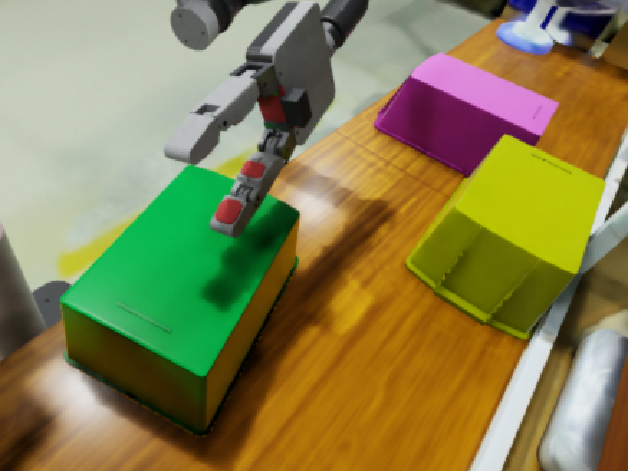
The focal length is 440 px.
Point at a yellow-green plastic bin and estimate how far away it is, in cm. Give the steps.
Position in the image: (522, 196)
Opposite edges: (455, 191), (573, 277)
Size in pixels = √((573 − 455)² + (277 − 191)²) = 146 px
True size ≈ 23.1 cm
Depth = focal length × true size / size in pixels = 440 × 23.1 / 146 = 69.6 cm
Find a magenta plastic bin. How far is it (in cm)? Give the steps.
Position in the image: (439, 117)
Opposite edges: (440, 163), (486, 72)
Size in pixels = √((486 − 440)² + (163 − 72)²) = 102 px
True size ≈ 23.7 cm
Depth = focal length × true size / size in pixels = 440 × 23.7 / 102 = 102.2 cm
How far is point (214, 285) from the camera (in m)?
0.528
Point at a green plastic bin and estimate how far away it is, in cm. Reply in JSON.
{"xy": [214, 287], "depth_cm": 52.6}
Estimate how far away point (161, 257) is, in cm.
54.5
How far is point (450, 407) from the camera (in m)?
0.613
